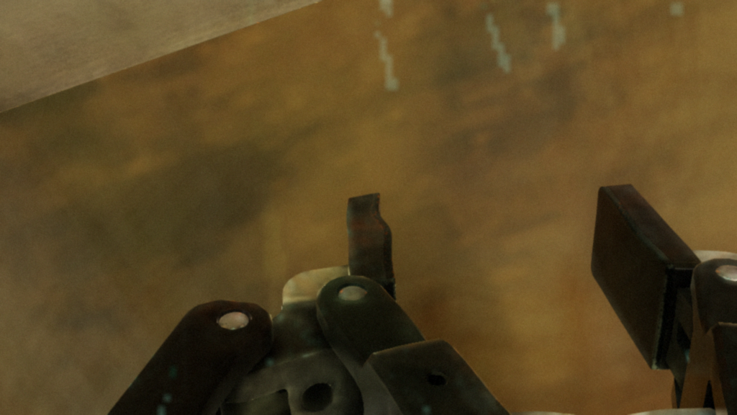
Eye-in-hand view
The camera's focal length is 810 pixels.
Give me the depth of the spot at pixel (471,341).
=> ~22.8 cm.
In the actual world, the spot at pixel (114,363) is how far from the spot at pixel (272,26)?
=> ~11.5 cm.
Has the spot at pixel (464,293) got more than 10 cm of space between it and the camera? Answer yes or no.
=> Yes.
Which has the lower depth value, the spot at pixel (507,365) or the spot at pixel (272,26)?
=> The spot at pixel (507,365).
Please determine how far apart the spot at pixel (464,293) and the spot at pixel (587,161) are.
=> ~5.2 cm.
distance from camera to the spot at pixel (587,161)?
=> ~23.3 cm.
